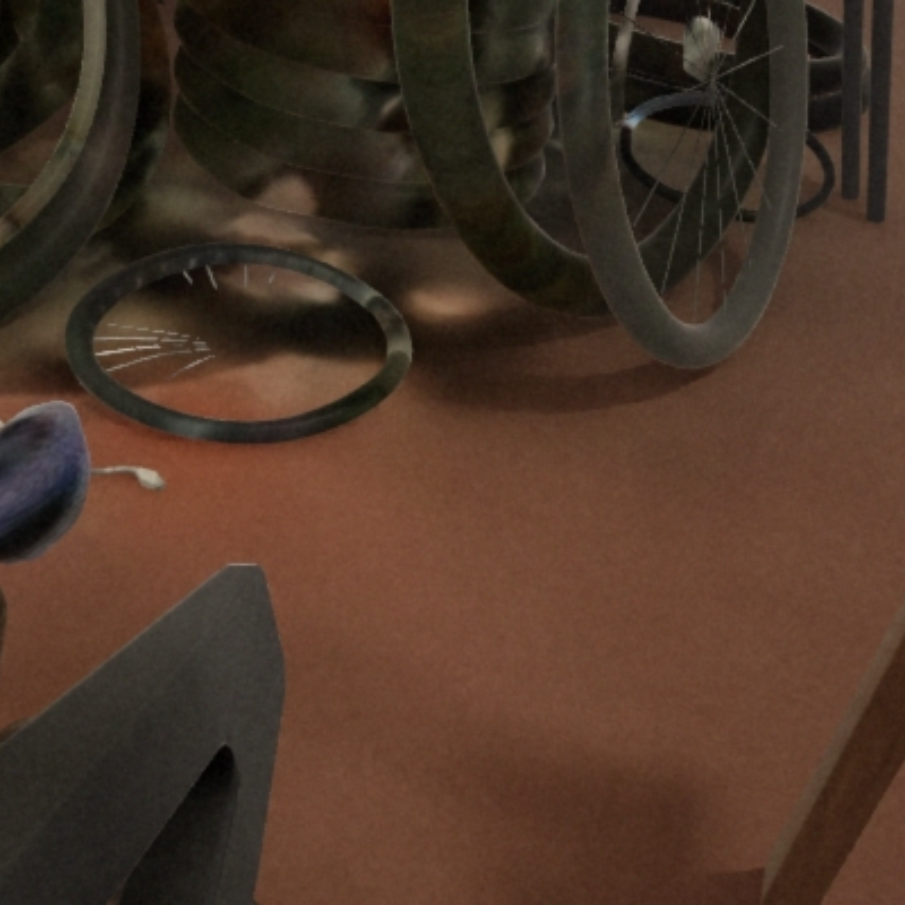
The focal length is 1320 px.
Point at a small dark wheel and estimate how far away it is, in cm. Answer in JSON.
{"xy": [123, 401], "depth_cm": 107.4}
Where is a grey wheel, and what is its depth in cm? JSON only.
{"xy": [602, 220], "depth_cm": 107.4}
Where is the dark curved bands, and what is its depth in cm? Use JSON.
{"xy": [324, 102], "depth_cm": 134.0}
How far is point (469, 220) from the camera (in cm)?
115.1
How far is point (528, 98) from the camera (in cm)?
144.0
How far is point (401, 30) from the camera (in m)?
1.066
